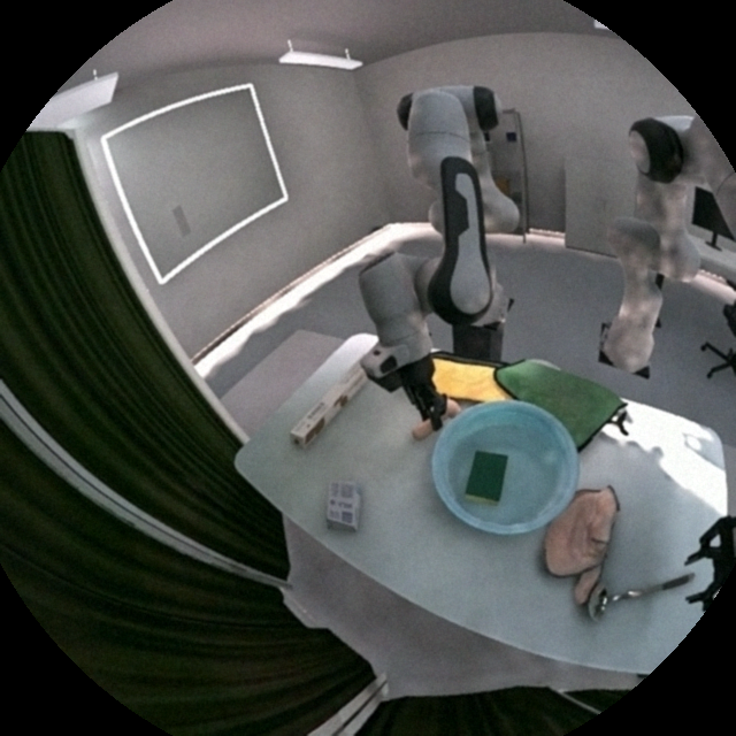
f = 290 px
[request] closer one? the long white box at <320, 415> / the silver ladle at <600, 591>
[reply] the silver ladle
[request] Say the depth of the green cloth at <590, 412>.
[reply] roughly 503mm
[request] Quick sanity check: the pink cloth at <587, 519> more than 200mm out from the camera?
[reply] yes
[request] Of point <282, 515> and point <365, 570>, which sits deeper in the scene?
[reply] point <282, 515>
